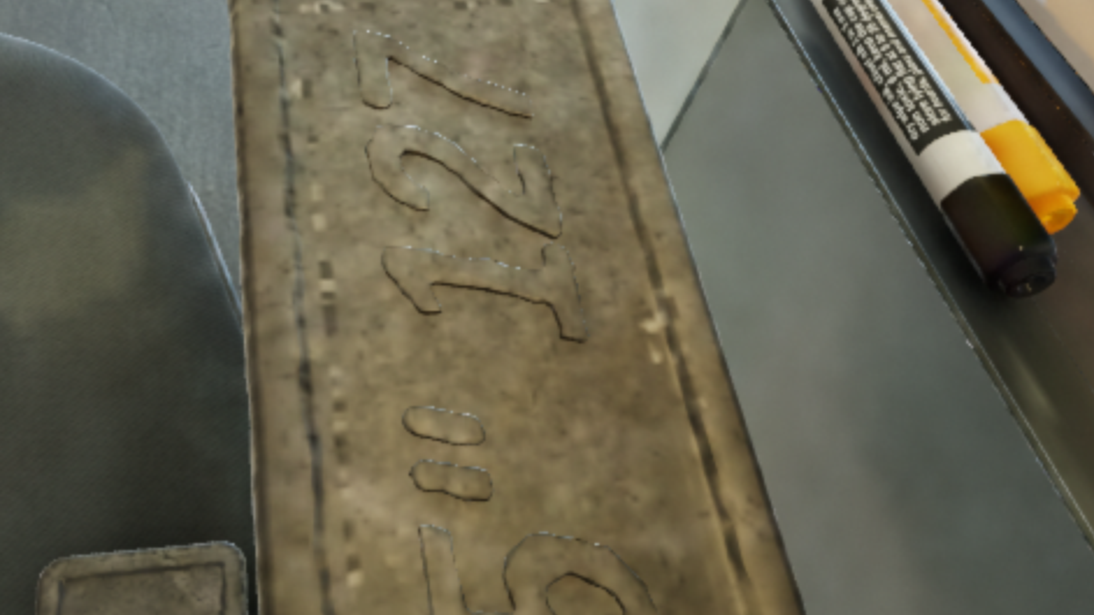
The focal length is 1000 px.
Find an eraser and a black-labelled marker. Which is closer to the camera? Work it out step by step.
Eraser: at (500, 237), depth ~ 11.2 cm
Black-labelled marker: at (874, 40), depth ~ 26.9 cm
Depths: 11.2 < 26.9
Closer to the camera: eraser
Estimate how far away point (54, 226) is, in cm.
35.1
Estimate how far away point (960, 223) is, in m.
0.235
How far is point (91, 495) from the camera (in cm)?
29.3
